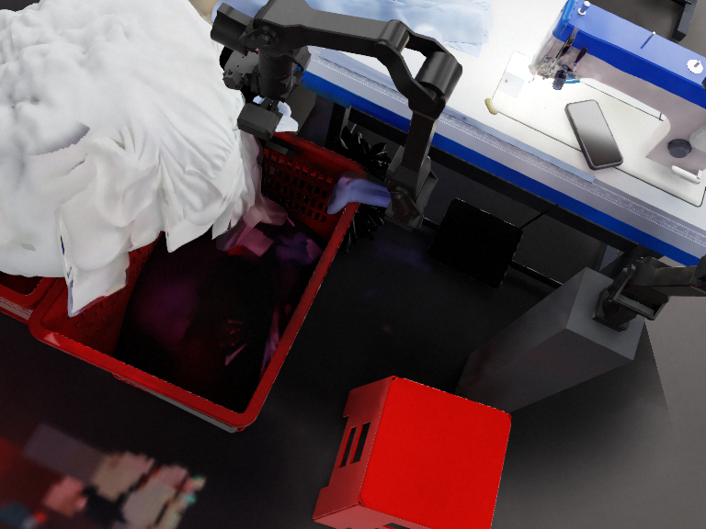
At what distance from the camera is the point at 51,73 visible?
103.7 centimetres

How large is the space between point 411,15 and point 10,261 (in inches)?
36.76

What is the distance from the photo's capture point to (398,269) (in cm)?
207.9

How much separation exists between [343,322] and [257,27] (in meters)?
1.137

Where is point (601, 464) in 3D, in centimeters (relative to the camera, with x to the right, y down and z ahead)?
(72.1, 58.0, 195.5)

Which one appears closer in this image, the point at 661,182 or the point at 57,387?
the point at 661,182

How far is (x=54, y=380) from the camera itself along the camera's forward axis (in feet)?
5.941

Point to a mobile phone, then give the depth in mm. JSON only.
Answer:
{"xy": [588, 131], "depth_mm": 1428}

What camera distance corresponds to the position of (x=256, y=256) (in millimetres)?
1639

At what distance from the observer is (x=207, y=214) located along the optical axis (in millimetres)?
1290

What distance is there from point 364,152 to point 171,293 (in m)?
0.632

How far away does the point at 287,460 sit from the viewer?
1827 millimetres

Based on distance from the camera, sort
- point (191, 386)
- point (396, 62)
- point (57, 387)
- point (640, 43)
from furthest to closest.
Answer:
point (57, 387) → point (191, 386) → point (640, 43) → point (396, 62)

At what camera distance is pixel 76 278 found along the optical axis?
1.212 metres

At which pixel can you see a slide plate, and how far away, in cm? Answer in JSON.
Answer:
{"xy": [514, 86], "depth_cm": 145.7}

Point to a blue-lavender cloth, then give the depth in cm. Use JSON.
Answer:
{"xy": [379, 196], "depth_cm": 151.2}

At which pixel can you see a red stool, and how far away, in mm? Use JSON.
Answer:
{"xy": [404, 479], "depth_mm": 1412}

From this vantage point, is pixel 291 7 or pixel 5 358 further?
pixel 5 358

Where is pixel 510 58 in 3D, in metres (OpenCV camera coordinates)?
(0.347, -0.454, 1.484)

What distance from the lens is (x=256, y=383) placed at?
1661 mm

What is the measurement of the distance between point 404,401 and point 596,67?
785 millimetres
